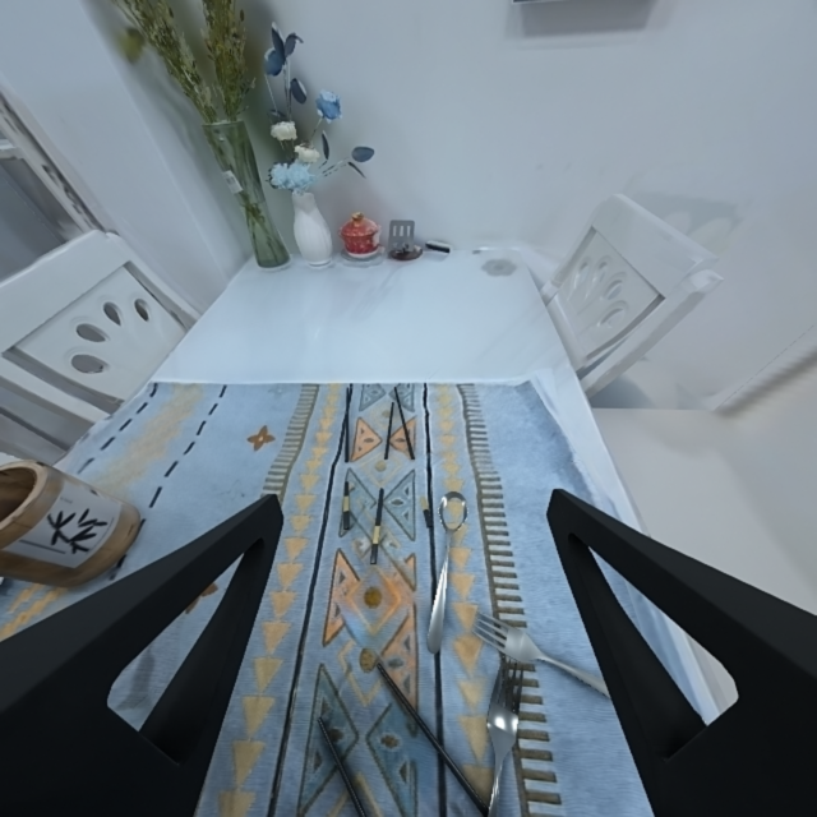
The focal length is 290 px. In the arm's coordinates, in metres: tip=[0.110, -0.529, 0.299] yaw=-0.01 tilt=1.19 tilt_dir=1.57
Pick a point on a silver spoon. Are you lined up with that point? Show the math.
Silver spoon: pixel (432, 633)
Spot straight below the gripper: (420, 603)
Offset right in the picture ≈ 0.010 m
Offset up in the picture ≈ -0.026 m
Picture right, in the arm's axes = (cos(yaw), sin(yaw)) = (cos(-0.01), sin(-0.01)) = (1.000, -0.010)
Picture up, in the arm's axes = (-sin(yaw), cos(yaw)) = (0.010, 1.000)
Move = offset right × picture right + offset up × picture up = 0.010 × (1.000, -0.010) + (-0.026) × (0.010, 1.000) = (0.010, -0.026) m
New position = tip + move = (0.110, -0.529) + (0.010, -0.026) = (0.120, -0.555) m
Distance to move = √(0.010² + (-0.026)²) = 0.028 m
Lined up (within 0.02 m)? 0.028 ≥ 0.02, so no
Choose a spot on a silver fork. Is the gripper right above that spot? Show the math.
Silver fork: pixel (522, 654)
Spot straight below the gripper: (420, 603)
Offset right in the picture ≈ 0.093 m
Offset up in the picture ≈ -0.042 m
Picture right, in the arm's axes = (cos(yaw), sin(yaw)) = (cos(-0.01), sin(-0.01)) = (1.000, -0.010)
Picture up, in the arm's axes = (-sin(yaw), cos(yaw)) = (0.010, 1.000)
Move = offset right × picture right + offset up × picture up = 0.093 × (1.000, -0.010) + (-0.042) × (0.010, 1.000) = (0.093, -0.043) m
New position = tip + move = (0.110, -0.529) + (0.093, -0.043) = (0.203, -0.572) m
Distance to move = √(0.093² + (-0.043)²) = 0.102 m
Lined up (within 0.02 m)? 0.102 ≥ 0.02, so no
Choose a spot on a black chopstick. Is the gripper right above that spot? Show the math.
Black chopstick: pixel (410, 709)
Spot straight below the gripper: (420, 603)
Offset right in the picture ≈ -0.011 m
Offset up in the picture ≈ -0.077 m
Picture right, in the arm's axes = (cos(yaw), sin(yaw)) = (cos(-0.01), sin(-0.01)) = (1.000, -0.010)
Picture up, in the arm's axes = (-sin(yaw), cos(yaw)) = (0.010, 1.000)
Move = offset right × picture right + offset up × picture up = -0.011 × (1.000, -0.010) + (-0.077) × (0.010, 1.000) = (-0.012, -0.077) m
New position = tip + move = (0.110, -0.529) + (-0.012, -0.077) = (0.098, -0.606) m
Distance to move = √((-0.012)² + (-0.077)²) = 0.078 m
Lined up (within 0.02 m)? 0.078 ≥ 0.02, so no
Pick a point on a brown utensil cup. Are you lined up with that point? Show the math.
Brown utensil cup: pixel (84, 534)
Spot straight below the gripper: (420, 603)
Offset right in the picture ≈ -0.344 m
Offset up in the picture ≈ 0.058 m
Picture right, in the arm's axes = (cos(yaw), sin(yaw)) = (cos(-0.01), sin(-0.01)) = (1.000, -0.010)
Picture up, in the arm's axes = (-sin(yaw), cos(yaw)) = (0.010, 1.000)
Move = offset right × picture right + offset up × picture up = -0.344 × (1.000, -0.010) + 0.058 × (0.010, 1.000) = (-0.343, 0.061) m
New position = tip + move = (0.110, -0.529) + (-0.343, 0.061) = (-0.233, -0.468) m
Distance to move = √((-0.343)² + 0.061²) = 0.348 m
Lined up (within 0.02 m)? 0.348 ≥ 0.02, so no
